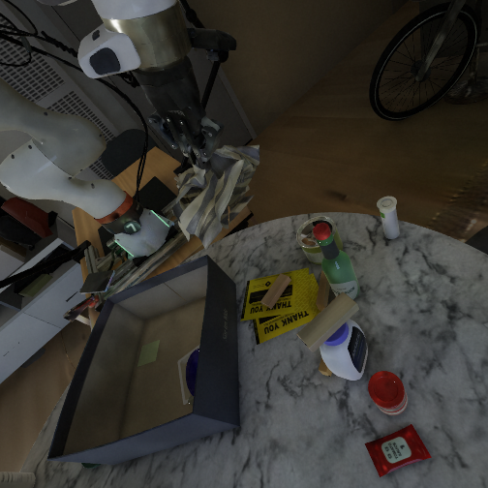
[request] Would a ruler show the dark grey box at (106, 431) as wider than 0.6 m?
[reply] No.
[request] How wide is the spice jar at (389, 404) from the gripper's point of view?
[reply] 0.043 m.
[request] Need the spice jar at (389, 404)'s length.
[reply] 0.064 m.
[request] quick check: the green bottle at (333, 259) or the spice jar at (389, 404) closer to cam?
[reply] The spice jar.
